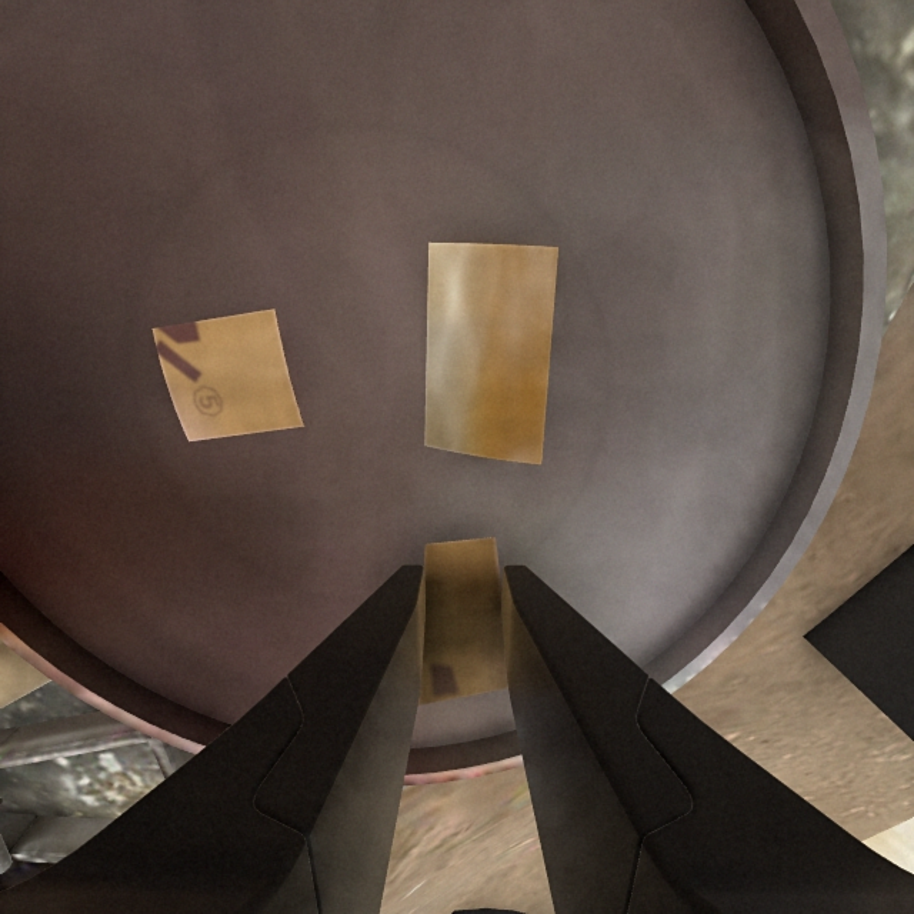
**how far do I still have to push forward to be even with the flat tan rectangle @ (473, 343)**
31 millimeters

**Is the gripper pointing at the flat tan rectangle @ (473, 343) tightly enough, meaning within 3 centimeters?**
No

